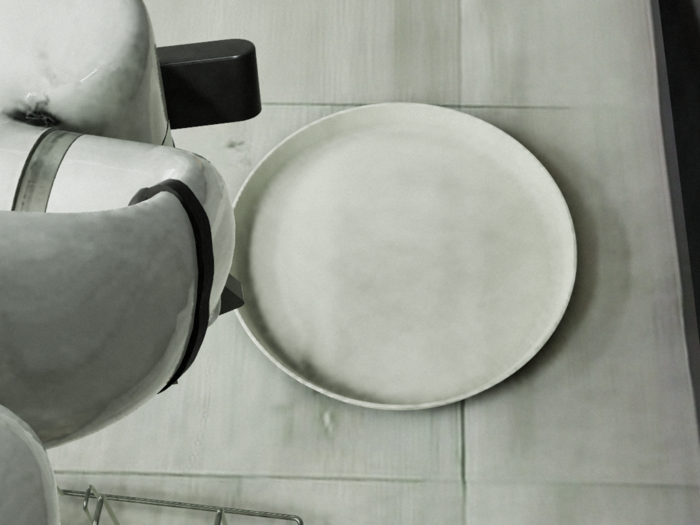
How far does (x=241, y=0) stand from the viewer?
42.92 inches

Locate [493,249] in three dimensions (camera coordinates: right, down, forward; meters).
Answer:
(0.104, -0.010, 0.961)

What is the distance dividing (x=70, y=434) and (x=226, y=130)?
0.63m

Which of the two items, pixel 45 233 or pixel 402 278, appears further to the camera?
pixel 402 278

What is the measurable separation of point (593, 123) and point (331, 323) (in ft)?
0.87

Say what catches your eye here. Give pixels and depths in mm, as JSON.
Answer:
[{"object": "white plate", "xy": [434, 284], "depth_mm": 949}]

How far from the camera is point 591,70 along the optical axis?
41.08 inches

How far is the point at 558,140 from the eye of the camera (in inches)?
39.82

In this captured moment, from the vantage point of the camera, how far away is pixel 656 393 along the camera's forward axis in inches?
35.64

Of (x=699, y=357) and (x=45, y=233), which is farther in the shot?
(x=699, y=357)

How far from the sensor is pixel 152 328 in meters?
0.42

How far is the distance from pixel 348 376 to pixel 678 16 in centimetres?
49.3

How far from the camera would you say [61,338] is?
394 millimetres

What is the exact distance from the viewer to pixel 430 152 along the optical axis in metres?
1.00

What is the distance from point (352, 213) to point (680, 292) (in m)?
0.24

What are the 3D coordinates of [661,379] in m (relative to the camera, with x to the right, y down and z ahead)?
(0.214, 0.080, 0.910)

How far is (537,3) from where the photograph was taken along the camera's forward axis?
107.9cm

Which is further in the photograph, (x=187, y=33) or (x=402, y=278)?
(x=187, y=33)
